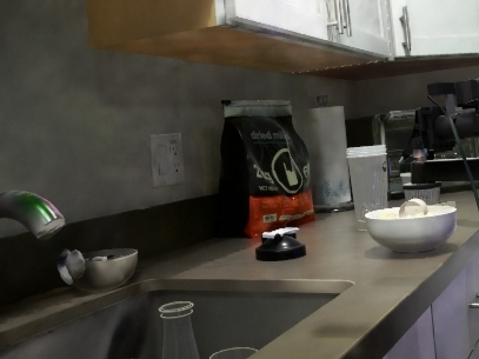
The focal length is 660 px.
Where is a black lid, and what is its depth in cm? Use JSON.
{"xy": [285, 240], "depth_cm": 122.5}
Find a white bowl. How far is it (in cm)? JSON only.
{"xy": [426, 234], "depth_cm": 111.6}
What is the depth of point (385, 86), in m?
2.610
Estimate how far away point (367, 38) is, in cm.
179.9
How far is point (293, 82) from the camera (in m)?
2.122
